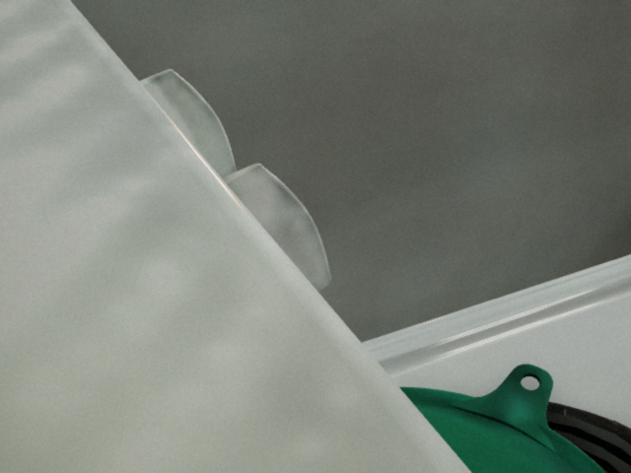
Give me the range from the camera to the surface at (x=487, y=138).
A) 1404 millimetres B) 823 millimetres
B) 823 millimetres
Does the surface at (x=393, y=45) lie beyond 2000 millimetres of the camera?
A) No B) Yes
A) No
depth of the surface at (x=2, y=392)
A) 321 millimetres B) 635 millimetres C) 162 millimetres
C) 162 millimetres
